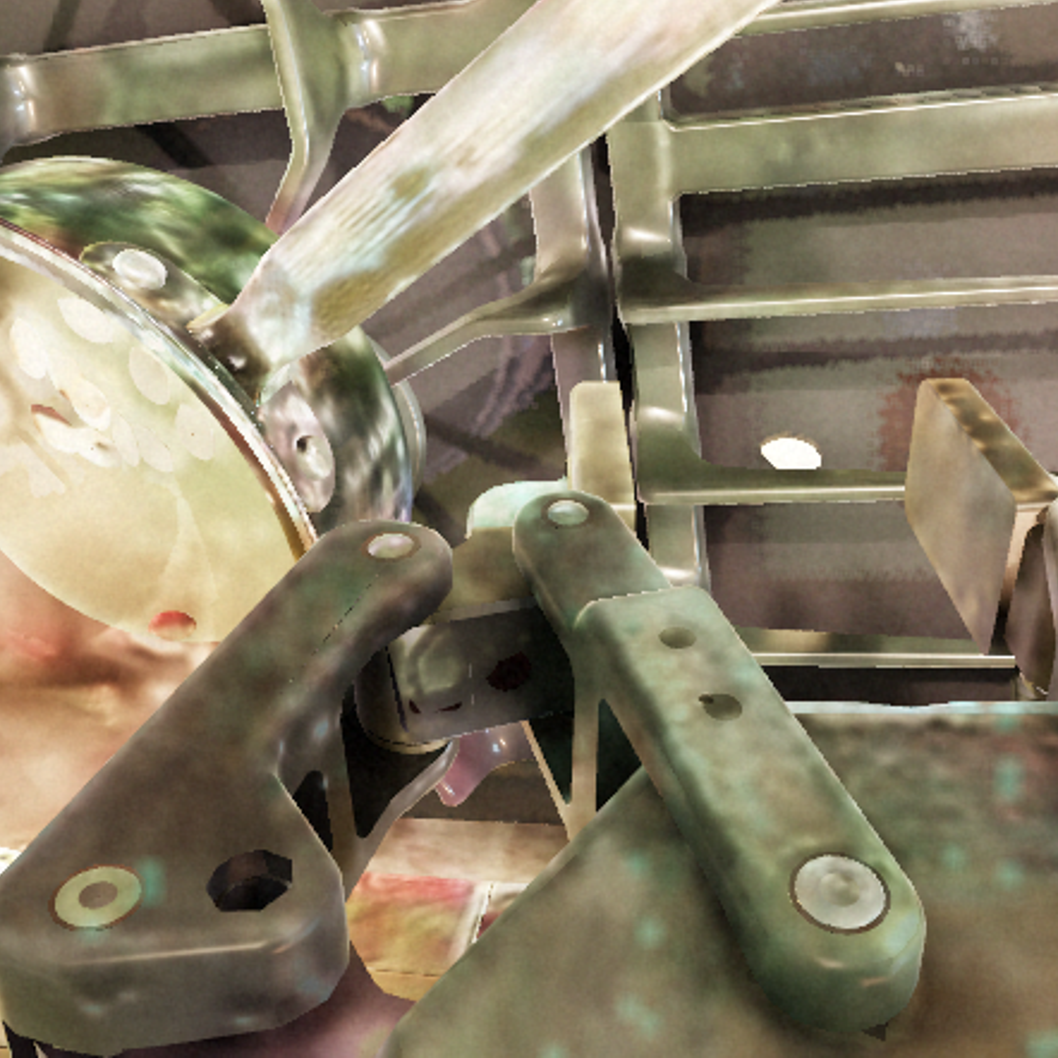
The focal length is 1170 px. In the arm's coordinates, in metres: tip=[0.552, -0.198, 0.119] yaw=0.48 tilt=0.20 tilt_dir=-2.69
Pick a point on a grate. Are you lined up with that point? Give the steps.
Grate: pixel (721, 161)
Going straight down, the gripper lands at: (790, 182)
Offset right in the picture ≈ -0.017 m
Offset up in the picture ≈ 0.010 m
Picture right, in the arm's axes = (cos(yaw), sin(yaw)) = (cos(0.48), sin(0.48)) = (0.887, 0.462)
Picture up, in the arm's axes = (-sin(yaw), cos(yaw)) = (-0.462, 0.887)
Move = offset right * picture right + offset up * picture up = -0.017 * (0.887, 0.462) + 0.010 * (-0.462, 0.887) = (-0.020, 0.001) m
Target = tip + move = (0.552, -0.198) + (-0.020, 0.001) = (0.532, -0.197) m
Distance to move = sqrt((-0.020)^2 + 0.001^2) = 0.02002 m
Lined up (within 0.02 m)? 0.02002 >= 0.02, so no
